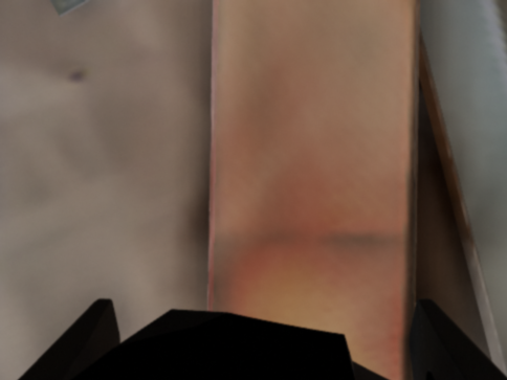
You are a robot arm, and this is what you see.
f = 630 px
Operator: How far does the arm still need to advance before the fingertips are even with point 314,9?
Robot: Still 3.8 centimetres.
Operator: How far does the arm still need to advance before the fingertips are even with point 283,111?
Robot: Still 2.5 centimetres.
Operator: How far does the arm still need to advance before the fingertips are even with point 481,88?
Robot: Still 4.3 centimetres.
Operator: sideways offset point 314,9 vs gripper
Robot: Around 1.1 centimetres right.
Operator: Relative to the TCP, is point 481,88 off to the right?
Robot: Yes
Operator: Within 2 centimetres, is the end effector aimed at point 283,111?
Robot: No
